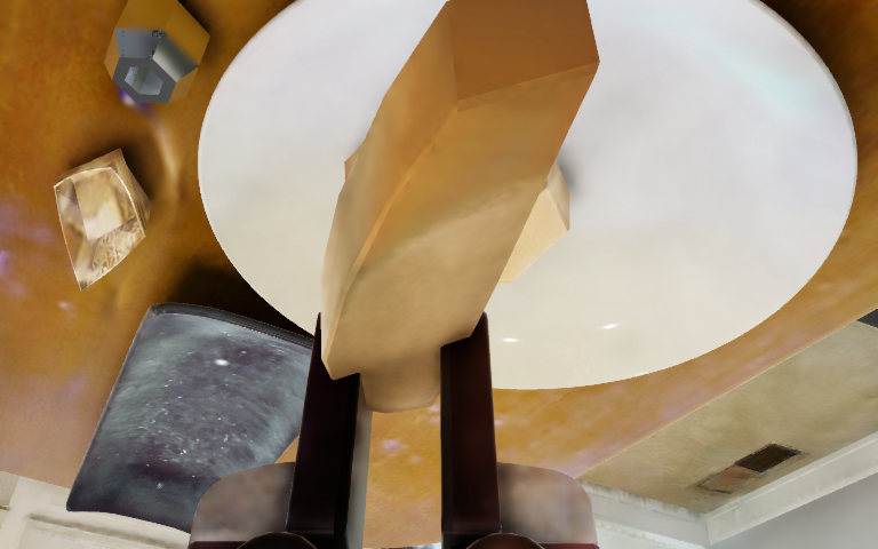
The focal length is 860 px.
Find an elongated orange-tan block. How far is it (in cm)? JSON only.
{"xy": [429, 191], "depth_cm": 9.1}
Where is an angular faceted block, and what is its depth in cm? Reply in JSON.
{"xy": [96, 233], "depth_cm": 32.3}
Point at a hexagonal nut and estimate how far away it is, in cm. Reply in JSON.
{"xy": [148, 56], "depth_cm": 25.3}
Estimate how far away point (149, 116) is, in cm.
30.6
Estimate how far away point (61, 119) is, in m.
0.31
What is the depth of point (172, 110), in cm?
30.3
